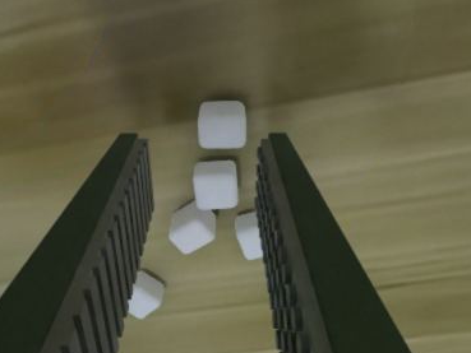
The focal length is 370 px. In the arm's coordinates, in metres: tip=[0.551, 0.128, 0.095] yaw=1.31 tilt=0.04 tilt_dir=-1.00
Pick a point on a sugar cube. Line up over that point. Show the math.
Sugar cube: at (218, 173)
Going straight down, the gripper lands at: (208, 132)
Offset right in the picture ≈ 0.003 m
Offset up in the picture ≈ -0.020 m
Picture right, in the arm's axes = (cos(yaw), sin(yaw)) = (cos(1.31), sin(1.31)) = (0.258, 0.966)
Picture up, in the arm's axes = (-sin(yaw), cos(yaw)) = (-0.966, 0.258)
Move = offset right · picture right + offset up · picture up = 0.003 · (0.258, 0.966) + (-0.020) · (-0.966, 0.258) = (0.020, -0.002) m
Goal = tip + move = (0.551, 0.128) + (0.020, -0.002) = (0.571, 0.126) m
Distance to move = √(0.020² + (-0.002)²) = 0.02010 m
Lined up to begin with (within 0.02 m)? 0.02010 ≥ 0.02, so no
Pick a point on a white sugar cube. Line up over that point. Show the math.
White sugar cube: at (225, 125)
Going straight down, the gripper lands at: (208, 132)
Offset right in the picture ≈ 0.006 m
Offset up in the picture ≈ 0.003 m
Picture right, in the arm's axes = (cos(yaw), sin(yaw)) = (cos(1.31), sin(1.31)) = (0.258, 0.966)
Picture up, in the arm's axes = (-sin(yaw), cos(yaw)) = (-0.966, 0.258)
Move = offset right · picture right + offset up · picture up = 0.006 · (0.258, 0.966) + 0.003 · (-0.966, 0.258) = (-0.001, 0.007) m
Goal = tip + move = (0.551, 0.128) + (-0.001, 0.007) = (0.550, 0.135) m
Distance to move = √((-0.001)² + 0.007²) = 0.007 m
Lined up to begin with (within 0.02 m)? 0.007 < 0.02, so yes
